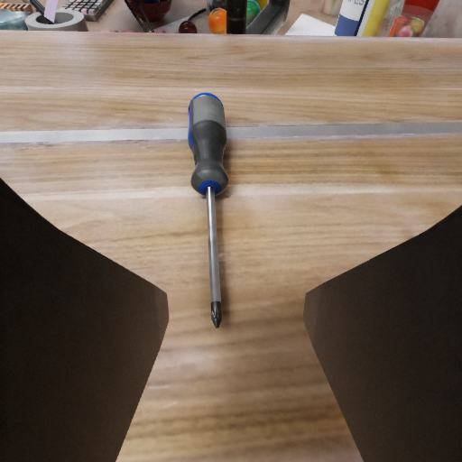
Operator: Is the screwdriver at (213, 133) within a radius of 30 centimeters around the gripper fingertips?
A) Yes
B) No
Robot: A) Yes
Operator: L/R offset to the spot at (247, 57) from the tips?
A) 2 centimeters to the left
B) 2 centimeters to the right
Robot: B) 2 centimeters to the right
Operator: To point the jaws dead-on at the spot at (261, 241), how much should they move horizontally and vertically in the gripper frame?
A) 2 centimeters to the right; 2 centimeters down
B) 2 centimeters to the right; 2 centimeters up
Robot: A) 2 centimeters to the right; 2 centimeters down
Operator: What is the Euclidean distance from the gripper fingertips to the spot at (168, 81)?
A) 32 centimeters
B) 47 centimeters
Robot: A) 32 centimeters
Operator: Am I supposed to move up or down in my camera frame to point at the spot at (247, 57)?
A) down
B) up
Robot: B) up
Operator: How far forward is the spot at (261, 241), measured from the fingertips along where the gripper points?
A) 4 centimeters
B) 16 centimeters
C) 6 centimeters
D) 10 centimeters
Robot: D) 10 centimeters
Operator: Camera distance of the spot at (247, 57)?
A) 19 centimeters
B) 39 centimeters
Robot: B) 39 centimeters
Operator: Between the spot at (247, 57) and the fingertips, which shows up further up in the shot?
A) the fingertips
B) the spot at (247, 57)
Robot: B) the spot at (247, 57)
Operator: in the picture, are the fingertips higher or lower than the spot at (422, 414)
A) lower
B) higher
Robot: B) higher
